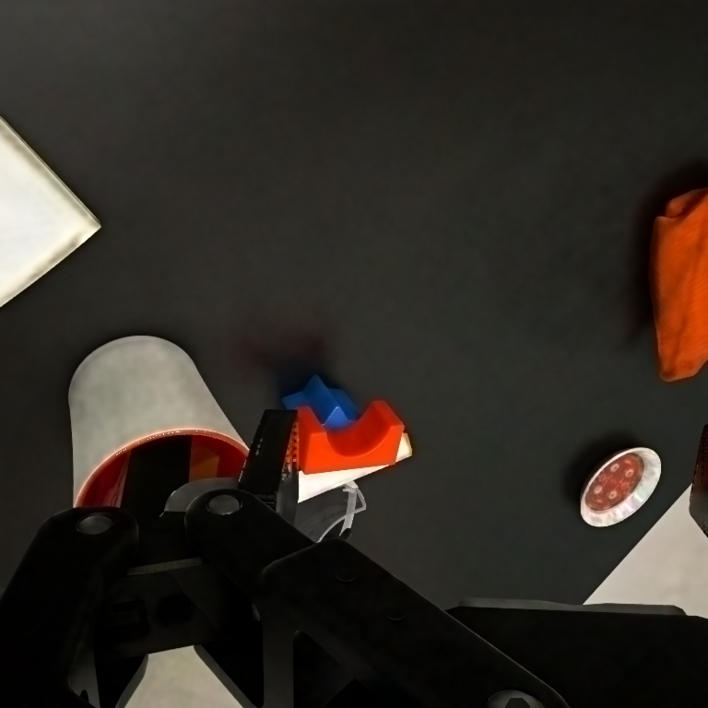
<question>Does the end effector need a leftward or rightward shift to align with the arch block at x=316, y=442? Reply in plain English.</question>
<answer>Compared with the jaws, the arch block at x=316, y=442 is off to the left.</answer>
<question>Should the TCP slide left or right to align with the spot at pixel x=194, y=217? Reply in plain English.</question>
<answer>To center on the spot at pixel x=194, y=217, the arm must translate left.</answer>
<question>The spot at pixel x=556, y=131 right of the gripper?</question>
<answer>Yes.</answer>
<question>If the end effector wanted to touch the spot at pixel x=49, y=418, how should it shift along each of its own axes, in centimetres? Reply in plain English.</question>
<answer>The fingertips will meet the spot at pixel x=49, y=418 after a gripper-frame move of 20.9cm left, 10.5cm down and 23.0cm forward.</answer>
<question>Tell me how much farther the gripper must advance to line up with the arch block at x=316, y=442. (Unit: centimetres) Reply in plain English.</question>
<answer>The remaining forward travel before the fingers are even with the arch block at x=316, y=442 is 22.5cm.</answer>
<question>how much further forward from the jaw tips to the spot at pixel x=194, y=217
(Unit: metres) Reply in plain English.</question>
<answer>The spot at pixel x=194, y=217 lies ahead of the gripper tips, along the gripper axis, by 0.248m.</answer>
